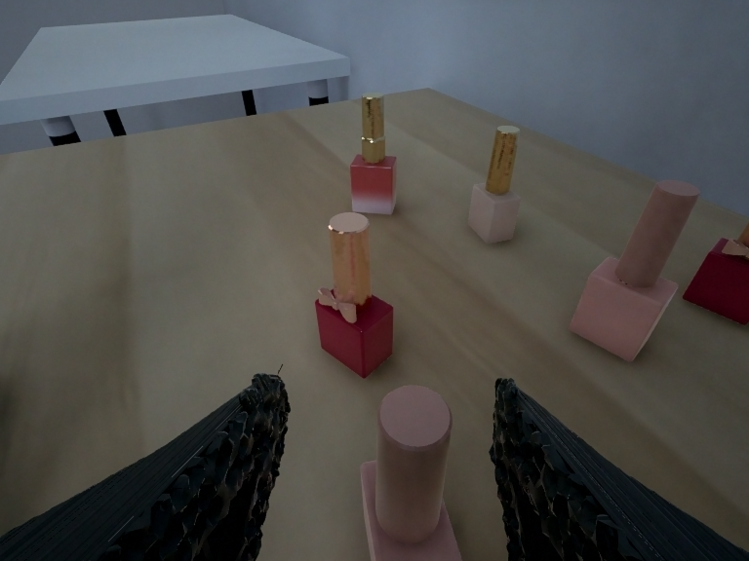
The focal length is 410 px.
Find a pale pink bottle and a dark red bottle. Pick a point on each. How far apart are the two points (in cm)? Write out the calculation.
Pale pink bottle: at (498, 221), depth ≈ 27.1 cm
Dark red bottle: at (355, 346), depth ≈ 18.1 cm
Difference in the image plane ≈ 11.4 cm
Depth difference = 27.1 - 18.1 = 9.0 cm
Distance = √(difference in the image plane² + depth difference²) = √(11.4² + 9.0²) = 14.5 cm
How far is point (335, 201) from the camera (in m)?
0.335
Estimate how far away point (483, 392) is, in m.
0.187
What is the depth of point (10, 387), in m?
0.193
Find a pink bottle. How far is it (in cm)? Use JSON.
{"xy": [629, 318], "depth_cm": 18.7}
